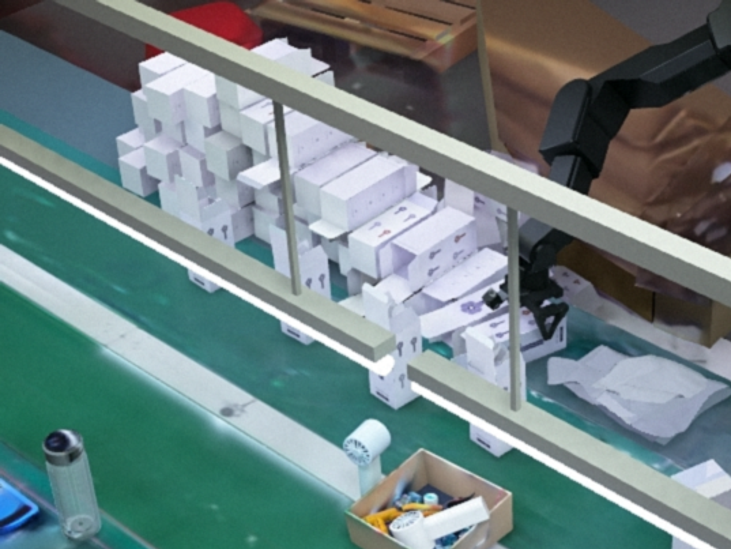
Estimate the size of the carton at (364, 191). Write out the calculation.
Actual size: about 20.0 cm
Edge pixels: (322, 217), (409, 164)
Size in pixels = sqrt((409 - 322)^2 + (217 - 164)^2) = 102 px
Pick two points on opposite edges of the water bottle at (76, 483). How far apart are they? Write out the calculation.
Actual size: about 6.6 cm
Edge pixels: (51, 489), (92, 480)
Size in pixels = sqrt((92 - 51)^2 + (489 - 480)^2) = 42 px
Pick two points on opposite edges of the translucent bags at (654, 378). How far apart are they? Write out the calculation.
Actual size: about 17.7 cm
Edge pixels: (608, 373), (705, 385)
Size in pixels = sqrt((705 - 608)^2 + (385 - 373)^2) = 98 px
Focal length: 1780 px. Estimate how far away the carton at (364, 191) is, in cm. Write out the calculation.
Distance = focal length * actual size / size in pixels = 1780 * 20.0 / 102 = 349.0 cm
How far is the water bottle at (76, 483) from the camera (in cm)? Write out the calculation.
Distance = focal length * actual size / size in pixels = 1780 * 6.6 / 42 = 279.7 cm
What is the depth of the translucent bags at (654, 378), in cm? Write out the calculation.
Distance = focal length * actual size / size in pixels = 1780 * 17.7 / 98 = 321.5 cm
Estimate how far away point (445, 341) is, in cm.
333.9
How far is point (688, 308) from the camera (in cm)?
449.7
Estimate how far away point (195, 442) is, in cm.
313.2
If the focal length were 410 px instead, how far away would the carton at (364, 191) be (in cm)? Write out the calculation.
Distance = focal length * actual size / size in pixels = 410 * 20.0 / 102 = 80.4 cm
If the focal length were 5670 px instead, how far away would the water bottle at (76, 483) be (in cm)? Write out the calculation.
Distance = focal length * actual size / size in pixels = 5670 * 6.6 / 42 = 891.0 cm
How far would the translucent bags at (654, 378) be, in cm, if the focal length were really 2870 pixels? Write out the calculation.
Distance = focal length * actual size / size in pixels = 2870 * 17.7 / 98 = 518.4 cm
